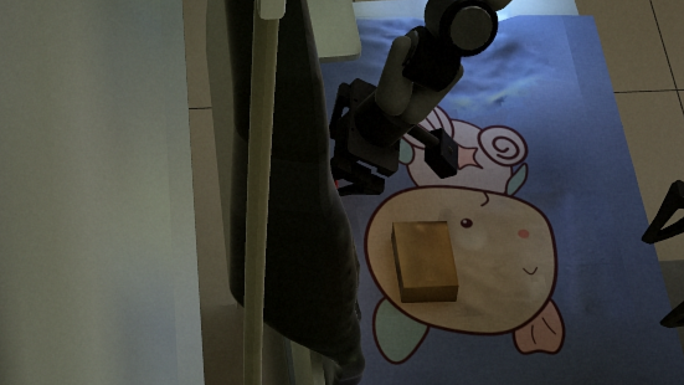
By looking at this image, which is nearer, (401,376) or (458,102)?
(401,376)

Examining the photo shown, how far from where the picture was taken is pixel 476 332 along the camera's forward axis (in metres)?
1.57

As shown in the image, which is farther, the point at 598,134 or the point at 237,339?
the point at 237,339

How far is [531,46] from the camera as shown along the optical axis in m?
1.80

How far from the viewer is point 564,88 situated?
69.70 inches

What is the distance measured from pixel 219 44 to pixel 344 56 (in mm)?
372

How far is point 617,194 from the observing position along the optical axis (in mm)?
1685

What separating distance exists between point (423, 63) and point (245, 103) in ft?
1.30

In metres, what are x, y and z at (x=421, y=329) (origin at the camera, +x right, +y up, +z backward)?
(0.087, -0.151, -1.563)

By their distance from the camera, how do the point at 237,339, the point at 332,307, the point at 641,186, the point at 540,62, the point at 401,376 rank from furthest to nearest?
1. the point at 641,186
2. the point at 237,339
3. the point at 540,62
4. the point at 401,376
5. the point at 332,307

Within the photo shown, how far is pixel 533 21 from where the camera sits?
1.83m

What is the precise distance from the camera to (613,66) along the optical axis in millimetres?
2757

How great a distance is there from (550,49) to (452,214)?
291mm

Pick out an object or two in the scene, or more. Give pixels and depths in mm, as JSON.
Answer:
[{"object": "brown block", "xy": [417, 268], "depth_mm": 1565}]

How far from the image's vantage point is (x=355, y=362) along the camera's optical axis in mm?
1338

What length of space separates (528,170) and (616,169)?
108mm

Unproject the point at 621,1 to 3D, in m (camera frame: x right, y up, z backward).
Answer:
(0.560, 0.382, -2.854)

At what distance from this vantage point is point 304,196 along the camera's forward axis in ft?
3.81
